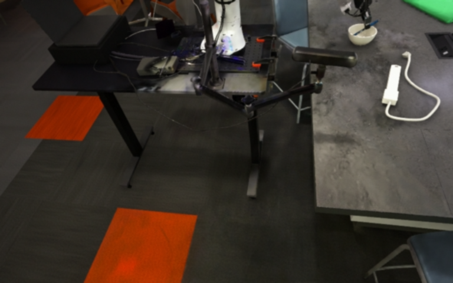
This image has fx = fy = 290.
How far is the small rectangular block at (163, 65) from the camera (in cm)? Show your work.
Actual size ~ 20.1 cm
Opposite edges: (137, 67), (178, 64)
Size in the image = sqrt((178 - 137)**2 + (67 - 64)**2) = 41 px
Depth = focal length * actual size / size in the image = 290 * 20.1 / 41 = 142.2 cm
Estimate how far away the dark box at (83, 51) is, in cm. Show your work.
Actual size ~ 43.1 cm
Opposite edges: (56, 62), (129, 33)
Size in the image = sqrt((129 - 56)**2 + (62 - 33)**2) = 79 px
Depth = focal length * actual size / size in the image = 290 * 43.1 / 79 = 158.2 cm
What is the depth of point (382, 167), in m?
0.969
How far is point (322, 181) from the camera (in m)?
0.959
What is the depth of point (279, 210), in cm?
195.8
